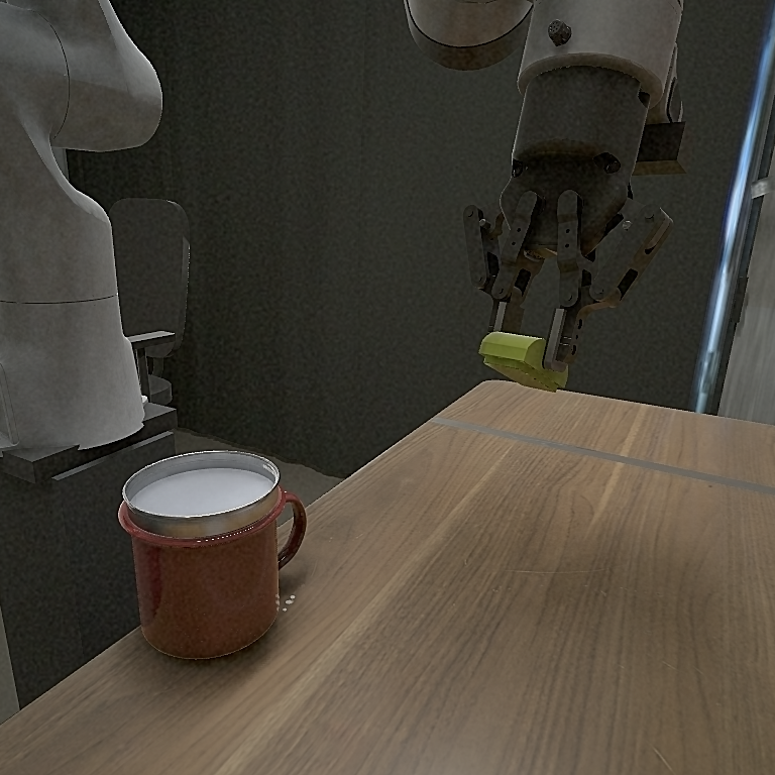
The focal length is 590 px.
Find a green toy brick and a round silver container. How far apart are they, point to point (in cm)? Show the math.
Green toy brick: at (504, 348), depth ≈ 36.0 cm
Round silver container: at (196, 479), depth ≈ 37.0 cm
Gap in the image plane ≈ 20.6 cm
Depth gap = 37.0 − 36.0 = 1.0 cm
Total distance = √(gap in the image plane² + depth gap²) = √(20.6² + 1.0²) = 20.6 cm
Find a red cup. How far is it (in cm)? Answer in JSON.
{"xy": [239, 600], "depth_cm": 33.0}
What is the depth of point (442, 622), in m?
0.371
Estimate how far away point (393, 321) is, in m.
2.224
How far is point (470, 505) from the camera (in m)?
0.517
